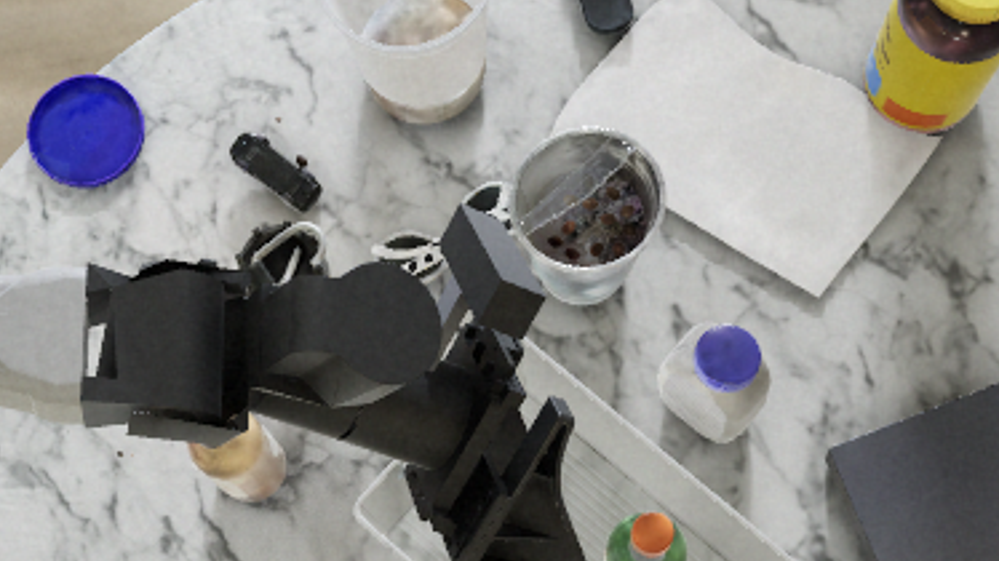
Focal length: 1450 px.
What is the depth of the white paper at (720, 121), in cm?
104.3
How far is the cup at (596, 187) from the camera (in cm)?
95.5
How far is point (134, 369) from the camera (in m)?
0.662
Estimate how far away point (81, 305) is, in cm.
65.9
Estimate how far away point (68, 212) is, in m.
1.060
